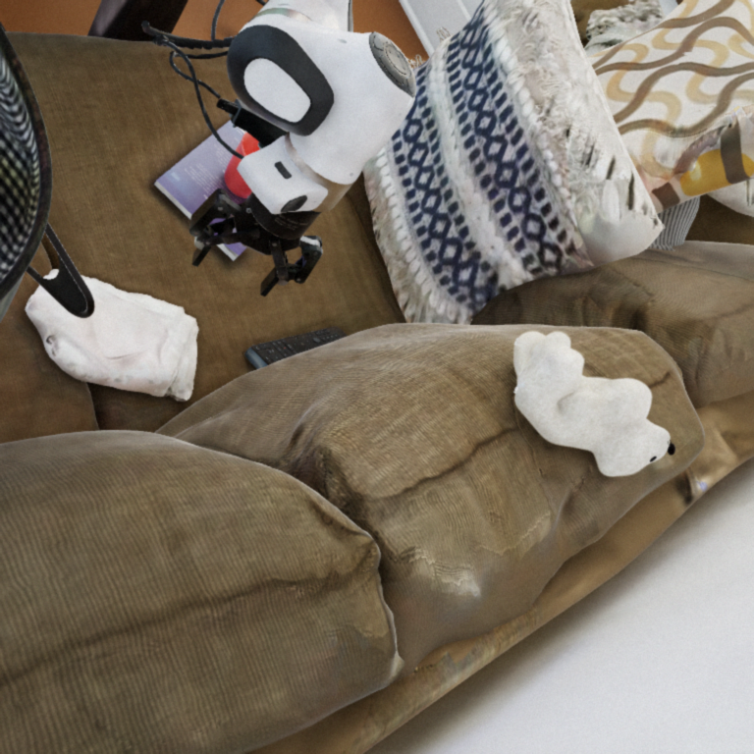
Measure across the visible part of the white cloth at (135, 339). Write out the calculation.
True size ≈ 20.9 cm
Edge pixels: (27, 315), (197, 354)
Size in pixels = √((197 - 27)² + (354 - 315)²) = 174 px
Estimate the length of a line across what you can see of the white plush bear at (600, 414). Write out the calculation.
True size ≈ 17.4 cm
Edge pixels: (513, 359), (664, 455)
Size in pixels = √((664 - 513)² + (455 - 359)²) = 179 px
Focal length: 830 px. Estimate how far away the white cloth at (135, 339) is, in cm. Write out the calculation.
Depth = focal length × true size / size in pixels = 830 × 20.9 / 174 = 99.7 cm
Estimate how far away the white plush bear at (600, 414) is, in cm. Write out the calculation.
Depth = focal length × true size / size in pixels = 830 × 17.4 / 179 = 80.7 cm
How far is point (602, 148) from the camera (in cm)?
110.4
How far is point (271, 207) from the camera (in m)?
0.84
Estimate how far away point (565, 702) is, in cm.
63.9
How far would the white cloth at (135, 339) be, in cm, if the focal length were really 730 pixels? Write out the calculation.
Depth = focal length × true size / size in pixels = 730 × 20.9 / 174 = 87.7 cm
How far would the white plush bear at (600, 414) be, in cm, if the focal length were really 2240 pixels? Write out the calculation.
Depth = focal length × true size / size in pixels = 2240 × 17.4 / 179 = 217.7 cm
